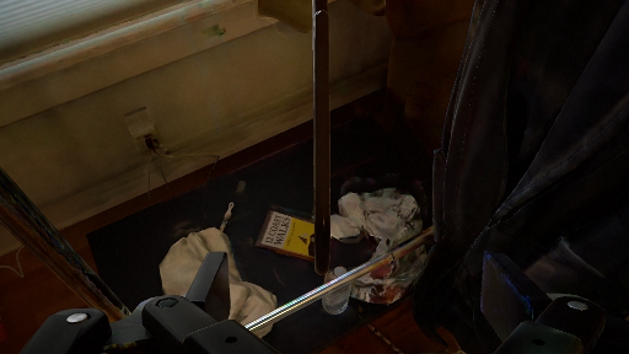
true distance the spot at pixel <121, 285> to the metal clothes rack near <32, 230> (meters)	0.94
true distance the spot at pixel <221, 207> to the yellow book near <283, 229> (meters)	0.19
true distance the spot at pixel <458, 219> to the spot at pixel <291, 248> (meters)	0.58
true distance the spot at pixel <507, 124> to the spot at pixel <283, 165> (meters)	0.78
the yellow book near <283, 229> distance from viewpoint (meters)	1.29
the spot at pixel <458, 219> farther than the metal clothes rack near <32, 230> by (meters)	0.41
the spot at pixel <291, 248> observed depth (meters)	1.26
